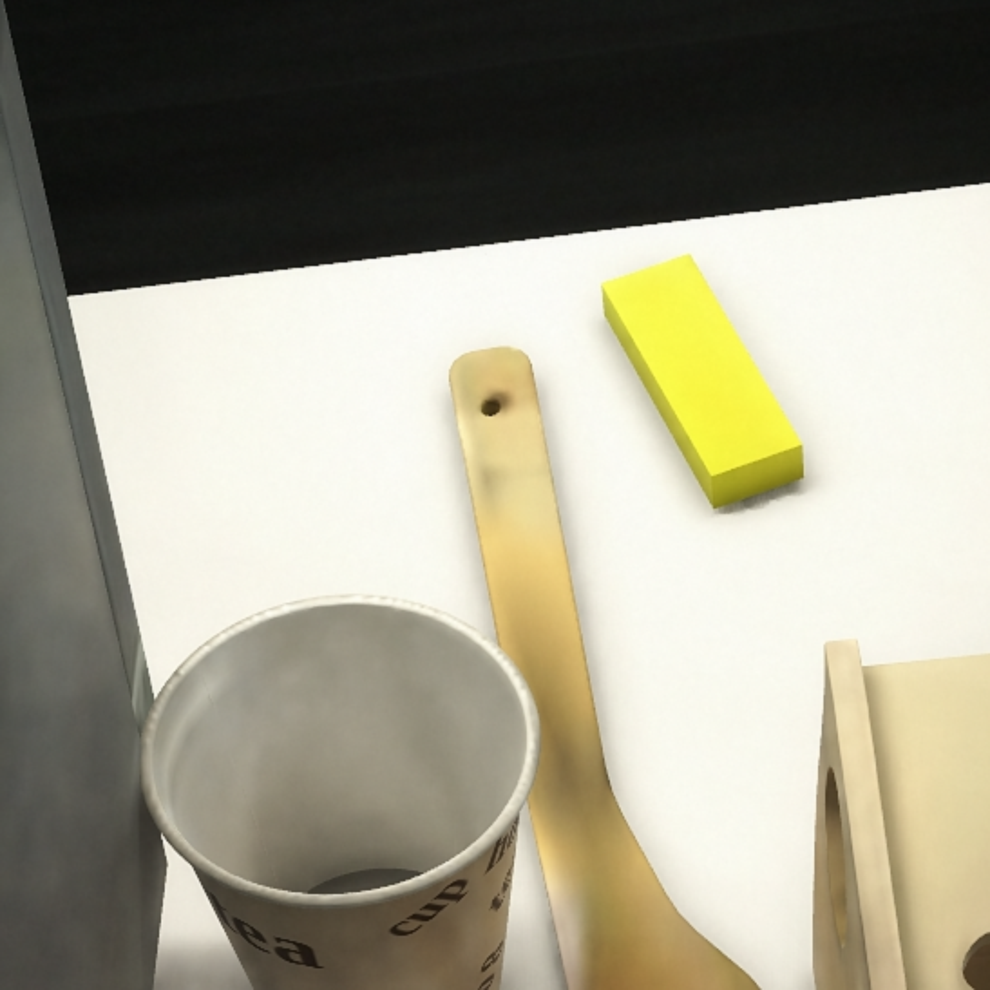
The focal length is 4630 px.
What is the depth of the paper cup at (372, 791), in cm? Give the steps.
Physical span ≈ 9.3 cm
Edge pixels: (143, 791), (530, 791)
Span in pixels = 530 - 143 = 387 px
Depth = focal length × physical span / span in pixels = 4630 × 9.3 / 387 = 111.3 cm
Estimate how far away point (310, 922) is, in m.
1.104
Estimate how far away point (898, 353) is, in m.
1.327
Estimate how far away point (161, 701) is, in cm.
112.4
